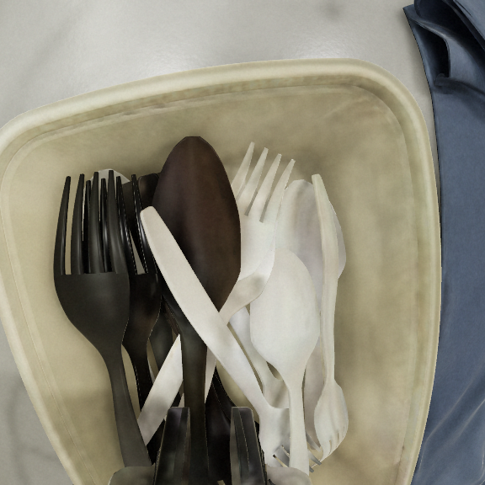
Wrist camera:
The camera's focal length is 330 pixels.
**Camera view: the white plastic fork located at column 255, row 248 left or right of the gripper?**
Right.

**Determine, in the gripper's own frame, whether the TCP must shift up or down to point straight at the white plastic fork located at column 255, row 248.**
Up.

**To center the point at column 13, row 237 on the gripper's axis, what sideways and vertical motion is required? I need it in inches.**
2.6 in to the left, 2.6 in up.

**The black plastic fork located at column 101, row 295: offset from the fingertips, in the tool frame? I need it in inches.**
1.4 in to the left, 1.7 in up, 0.5 in forward.

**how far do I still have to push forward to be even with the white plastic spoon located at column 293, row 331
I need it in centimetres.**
3.0 cm.

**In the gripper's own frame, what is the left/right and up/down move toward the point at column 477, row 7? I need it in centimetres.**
14.4 cm to the right, 18.8 cm up.

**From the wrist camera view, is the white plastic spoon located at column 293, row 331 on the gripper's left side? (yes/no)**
No.

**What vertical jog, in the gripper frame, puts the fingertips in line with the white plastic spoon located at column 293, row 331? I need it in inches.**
0.9 in up.

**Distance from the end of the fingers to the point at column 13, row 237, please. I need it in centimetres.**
9.2 cm.

